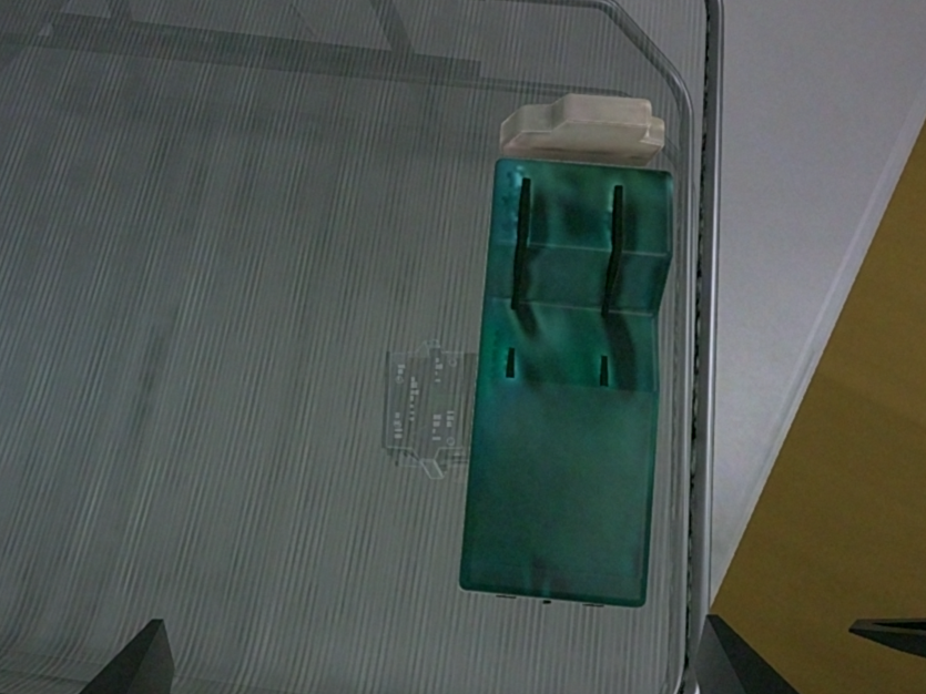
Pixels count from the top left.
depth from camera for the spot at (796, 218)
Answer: In camera coordinates, the spot at (796, 218) has a depth of 413 millimeters.
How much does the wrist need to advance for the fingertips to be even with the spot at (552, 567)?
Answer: Only counting the approach direction, the spot at (552, 567) is forward of the fingertip plane by 63 millimeters.
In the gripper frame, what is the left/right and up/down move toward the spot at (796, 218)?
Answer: The alignment correction needed for the spot at (796, 218) in gripper coordinates is 185 millimeters to the right and 57 millimeters down.
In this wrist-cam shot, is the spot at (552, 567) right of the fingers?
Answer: yes
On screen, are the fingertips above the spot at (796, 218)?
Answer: No.
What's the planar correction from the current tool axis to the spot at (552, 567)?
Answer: The in-plane displacement from the gripper axis to the spot at (552, 567) amounts to 26 millimeters to the right and 47 millimeters down.
